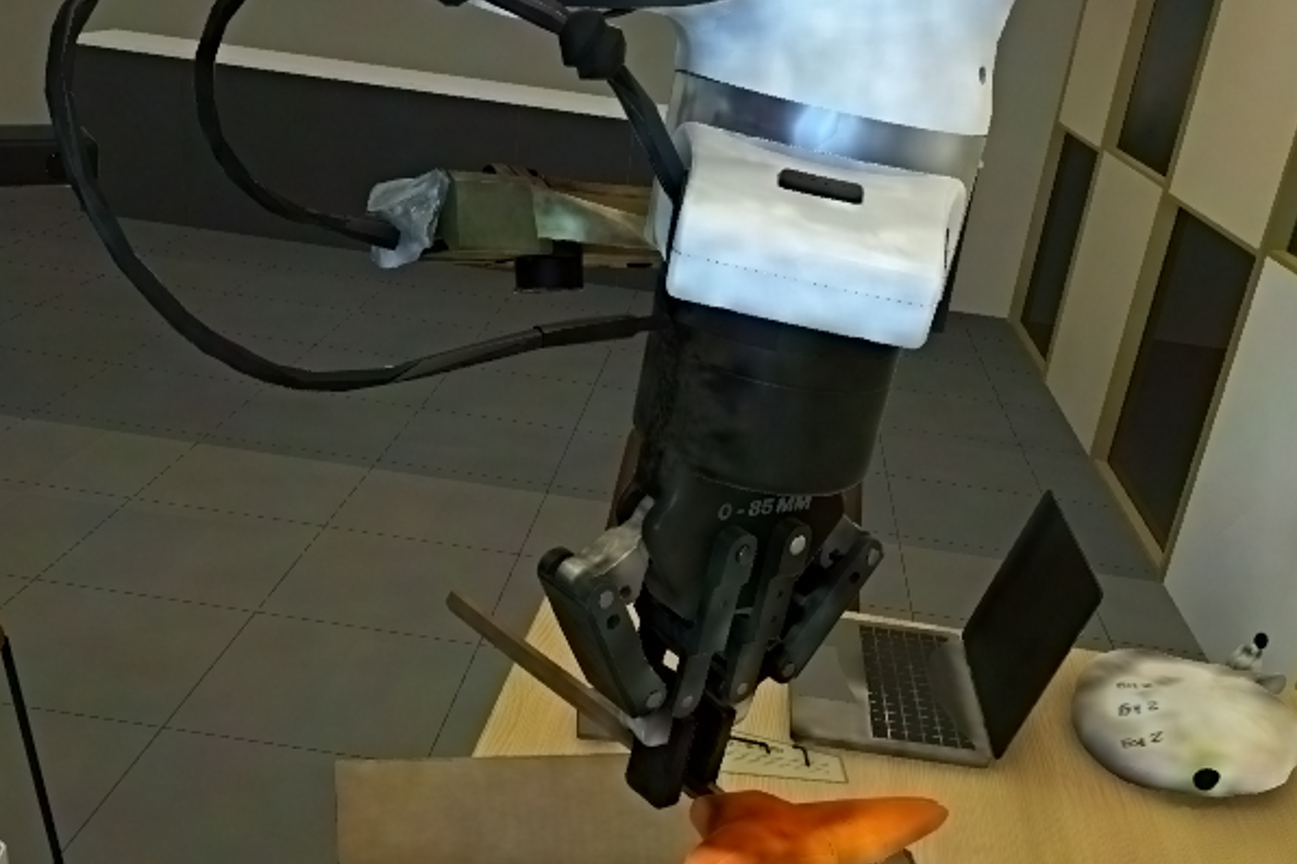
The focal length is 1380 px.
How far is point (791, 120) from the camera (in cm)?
34.6
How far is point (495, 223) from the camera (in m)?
0.40
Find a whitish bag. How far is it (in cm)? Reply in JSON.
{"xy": [1232, 749], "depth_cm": 139.4}
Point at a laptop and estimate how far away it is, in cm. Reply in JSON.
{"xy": [1039, 606], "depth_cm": 143.6}
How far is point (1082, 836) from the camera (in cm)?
130.6
